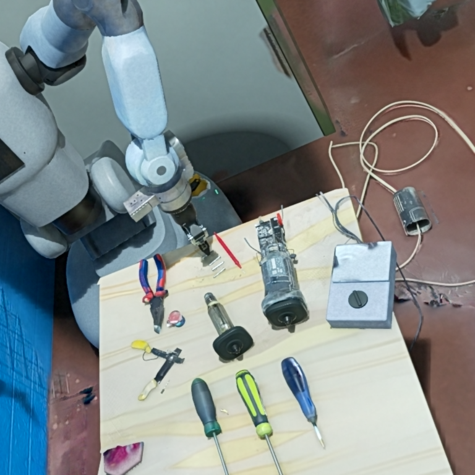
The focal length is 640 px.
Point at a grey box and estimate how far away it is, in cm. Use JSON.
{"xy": [346, 307], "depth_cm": 112.0}
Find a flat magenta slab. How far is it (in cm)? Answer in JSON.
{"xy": [112, 463], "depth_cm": 122.7}
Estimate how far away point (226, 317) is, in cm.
124.4
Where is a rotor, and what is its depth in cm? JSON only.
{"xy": [226, 340], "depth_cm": 118.7}
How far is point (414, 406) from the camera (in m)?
1.015
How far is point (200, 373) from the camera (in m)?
1.247
